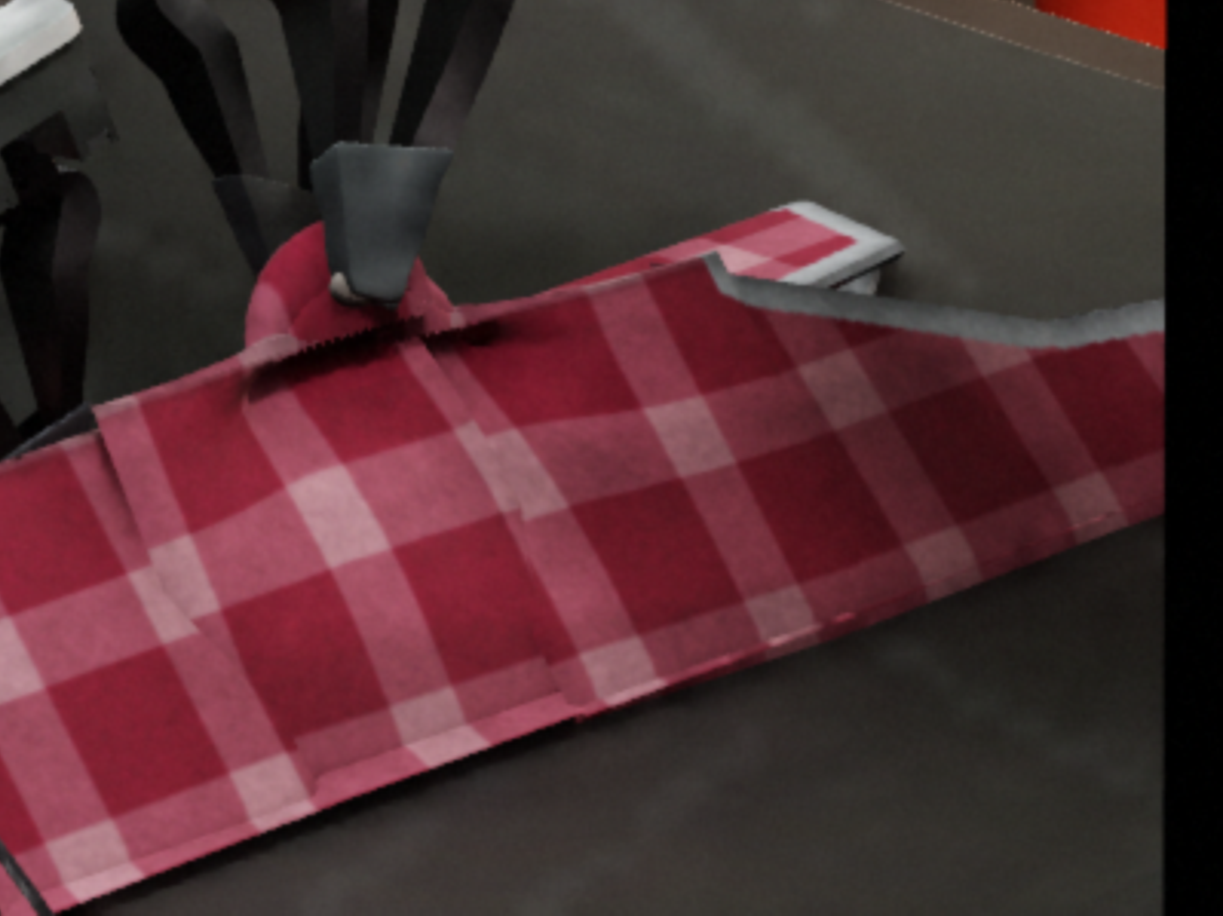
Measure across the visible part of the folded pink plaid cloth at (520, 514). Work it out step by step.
True size ≈ 8.8 cm
Endpoints: (441, 288), (592, 716)
Apparent size = sqrt((592 - 441)^2 + (716 - 288)^2) = 454 px
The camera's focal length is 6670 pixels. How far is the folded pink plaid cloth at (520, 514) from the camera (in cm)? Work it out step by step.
Distance = focal length * true size / apparent size = 6670 * 8.8 / 454 = 129.3 cm
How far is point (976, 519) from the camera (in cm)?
128.1
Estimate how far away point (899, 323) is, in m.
1.30
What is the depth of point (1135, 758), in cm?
120.0
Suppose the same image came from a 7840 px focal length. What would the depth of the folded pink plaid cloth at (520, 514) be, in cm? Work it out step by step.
Distance = focal length * true size / apparent size = 7840 * 8.8 / 454 = 152.0 cm
